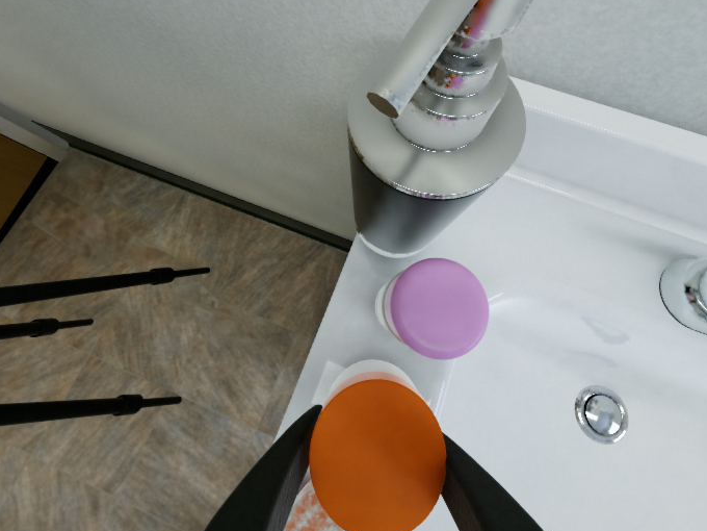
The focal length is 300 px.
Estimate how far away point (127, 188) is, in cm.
115.2
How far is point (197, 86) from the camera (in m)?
0.376
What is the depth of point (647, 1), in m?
0.138
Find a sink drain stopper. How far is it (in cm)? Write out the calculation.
Location: (601, 421)
Opposite edges: (588, 422), (618, 407)
Size in the image = √((618 - 588)² + (422 - 407)²) = 34 px
Actual size ≈ 3.7 cm
Distance from the camera = focal length × actual size / size in the image = 300 × 3.7 / 34 = 32.6 cm
